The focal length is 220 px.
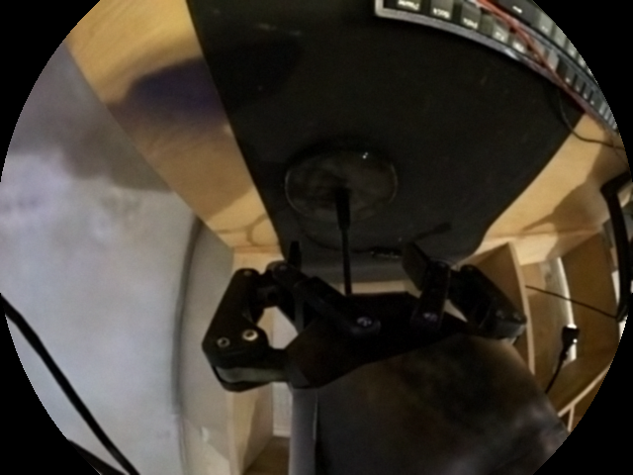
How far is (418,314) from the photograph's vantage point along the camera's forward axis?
0.242ft

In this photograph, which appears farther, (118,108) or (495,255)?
(495,255)

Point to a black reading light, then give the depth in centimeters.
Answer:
[318,186], 22.2 centimeters

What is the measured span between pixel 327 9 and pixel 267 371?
194mm

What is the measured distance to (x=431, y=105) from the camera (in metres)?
0.149

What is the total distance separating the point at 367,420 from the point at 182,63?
0.718 ft

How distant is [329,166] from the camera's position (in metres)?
0.196

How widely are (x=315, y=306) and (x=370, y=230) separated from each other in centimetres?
28.2

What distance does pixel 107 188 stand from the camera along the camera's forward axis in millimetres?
370

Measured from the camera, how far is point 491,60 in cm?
9.6

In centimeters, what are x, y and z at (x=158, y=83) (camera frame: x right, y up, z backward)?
(-13.4, 13.1, -12.1)

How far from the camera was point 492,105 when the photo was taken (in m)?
0.133

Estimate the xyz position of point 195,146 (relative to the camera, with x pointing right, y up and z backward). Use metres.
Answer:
(-0.127, 0.095, -0.194)

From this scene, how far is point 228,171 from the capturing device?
9.16 inches

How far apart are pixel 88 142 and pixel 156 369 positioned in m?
0.657

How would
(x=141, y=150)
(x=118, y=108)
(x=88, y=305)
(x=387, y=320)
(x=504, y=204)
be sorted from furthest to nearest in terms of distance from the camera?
(x=88, y=305)
(x=504, y=204)
(x=141, y=150)
(x=118, y=108)
(x=387, y=320)

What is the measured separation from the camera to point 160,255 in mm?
577

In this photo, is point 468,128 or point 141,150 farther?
point 141,150

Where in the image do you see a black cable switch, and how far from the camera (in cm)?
(379, 253), 36.9 cm
